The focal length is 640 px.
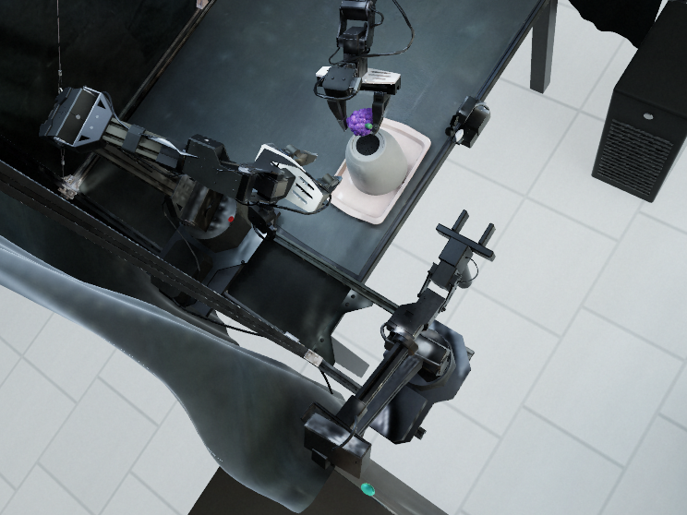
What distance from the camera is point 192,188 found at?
125.2 cm

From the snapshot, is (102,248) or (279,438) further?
(102,248)

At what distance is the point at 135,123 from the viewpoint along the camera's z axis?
1573mm

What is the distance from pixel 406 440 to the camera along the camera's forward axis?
3.804ft

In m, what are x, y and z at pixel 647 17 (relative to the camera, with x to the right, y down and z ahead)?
(0.813, -0.640, 1.727)

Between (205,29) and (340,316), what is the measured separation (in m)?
0.832

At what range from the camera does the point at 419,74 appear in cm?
142.1

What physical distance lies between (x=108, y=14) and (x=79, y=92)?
1.664ft

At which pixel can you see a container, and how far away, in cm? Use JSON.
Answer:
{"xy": [376, 152], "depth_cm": 125.9}

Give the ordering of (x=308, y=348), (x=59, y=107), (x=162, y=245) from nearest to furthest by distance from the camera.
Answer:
(x=59, y=107)
(x=308, y=348)
(x=162, y=245)

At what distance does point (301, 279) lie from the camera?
4.393 feet

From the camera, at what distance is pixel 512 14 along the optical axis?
1.411 metres

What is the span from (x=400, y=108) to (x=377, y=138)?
0.175 meters

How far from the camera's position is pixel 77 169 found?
155.0 centimetres

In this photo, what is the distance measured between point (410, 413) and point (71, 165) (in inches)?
39.53

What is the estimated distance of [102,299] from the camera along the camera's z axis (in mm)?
600

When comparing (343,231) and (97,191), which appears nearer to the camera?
(343,231)

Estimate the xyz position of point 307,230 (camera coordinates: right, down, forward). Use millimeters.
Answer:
(-78, -58, 1370)

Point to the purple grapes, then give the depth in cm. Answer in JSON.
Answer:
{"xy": [358, 122], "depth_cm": 119.8}
